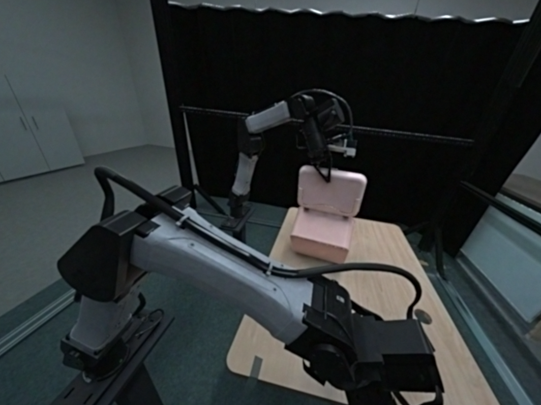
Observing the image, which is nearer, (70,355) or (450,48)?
(70,355)

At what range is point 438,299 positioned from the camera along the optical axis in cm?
58.4

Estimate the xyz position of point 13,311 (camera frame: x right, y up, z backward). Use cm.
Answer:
(-134.8, -59.0, -122.5)

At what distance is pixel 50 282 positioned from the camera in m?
1.403

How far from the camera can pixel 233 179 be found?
2345mm

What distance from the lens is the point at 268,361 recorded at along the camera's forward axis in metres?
0.452

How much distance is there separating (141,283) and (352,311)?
54.3 cm

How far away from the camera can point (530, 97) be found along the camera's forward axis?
1.071 meters

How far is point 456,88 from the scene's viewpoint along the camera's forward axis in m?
1.285

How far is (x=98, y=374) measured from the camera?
413 mm

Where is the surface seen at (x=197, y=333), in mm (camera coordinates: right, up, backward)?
(-367, -702, -1092)

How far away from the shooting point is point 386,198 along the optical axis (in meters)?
1.915

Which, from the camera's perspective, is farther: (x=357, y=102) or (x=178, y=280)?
(x=357, y=102)

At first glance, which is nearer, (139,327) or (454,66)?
(139,327)

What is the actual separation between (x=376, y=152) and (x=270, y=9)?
1.387m

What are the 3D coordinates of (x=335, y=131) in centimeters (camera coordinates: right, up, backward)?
(62.5, 65.7, -173.2)

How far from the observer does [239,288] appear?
194mm

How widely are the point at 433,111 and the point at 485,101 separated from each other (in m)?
0.310

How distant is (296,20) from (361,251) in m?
1.696

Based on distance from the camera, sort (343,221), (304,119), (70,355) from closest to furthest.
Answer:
(70,355) < (304,119) < (343,221)

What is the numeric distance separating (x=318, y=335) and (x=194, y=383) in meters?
1.054

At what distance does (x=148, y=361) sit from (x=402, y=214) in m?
2.362

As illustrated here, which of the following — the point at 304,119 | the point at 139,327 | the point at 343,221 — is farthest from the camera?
the point at 343,221
